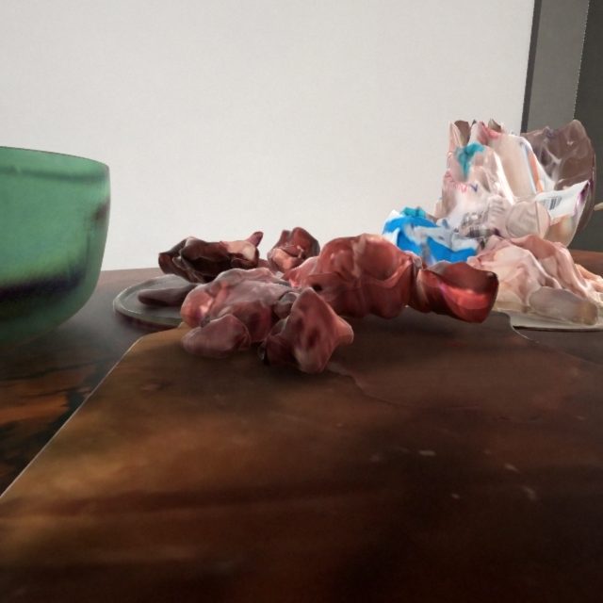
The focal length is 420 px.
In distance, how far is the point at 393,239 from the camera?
0.451m

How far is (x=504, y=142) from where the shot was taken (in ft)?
1.413

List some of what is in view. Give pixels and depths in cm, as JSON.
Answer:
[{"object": "pale chicken trimming", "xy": [579, 308], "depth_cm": 33.7}]

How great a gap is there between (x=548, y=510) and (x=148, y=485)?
0.115m

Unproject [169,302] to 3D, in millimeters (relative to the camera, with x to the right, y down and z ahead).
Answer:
(-126, 1, 401)

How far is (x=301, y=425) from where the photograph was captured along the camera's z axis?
0.161 m

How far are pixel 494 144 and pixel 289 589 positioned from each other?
1.547ft

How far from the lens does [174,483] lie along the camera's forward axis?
0.128 m

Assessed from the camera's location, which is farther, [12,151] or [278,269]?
[278,269]

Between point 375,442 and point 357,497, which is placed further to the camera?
point 375,442

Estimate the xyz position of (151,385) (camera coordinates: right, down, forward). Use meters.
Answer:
(-0.070, 0.039, 0.196)

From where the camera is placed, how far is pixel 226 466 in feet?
0.447

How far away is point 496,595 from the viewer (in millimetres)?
91

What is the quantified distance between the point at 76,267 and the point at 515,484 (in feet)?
0.957

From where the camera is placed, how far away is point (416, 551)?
10.3cm

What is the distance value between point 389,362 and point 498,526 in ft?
0.375

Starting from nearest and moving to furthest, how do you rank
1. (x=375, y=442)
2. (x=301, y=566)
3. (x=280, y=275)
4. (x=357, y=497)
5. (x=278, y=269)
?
1. (x=301, y=566)
2. (x=357, y=497)
3. (x=375, y=442)
4. (x=278, y=269)
5. (x=280, y=275)

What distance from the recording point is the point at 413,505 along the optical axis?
4.66 inches
